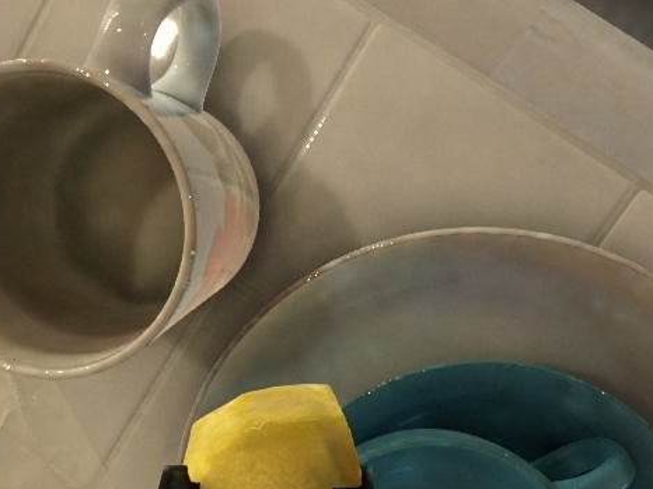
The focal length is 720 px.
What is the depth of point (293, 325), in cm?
26.5
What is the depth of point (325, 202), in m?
0.276
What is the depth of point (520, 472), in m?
0.240
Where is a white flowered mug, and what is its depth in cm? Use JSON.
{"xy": [53, 224], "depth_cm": 27.4}
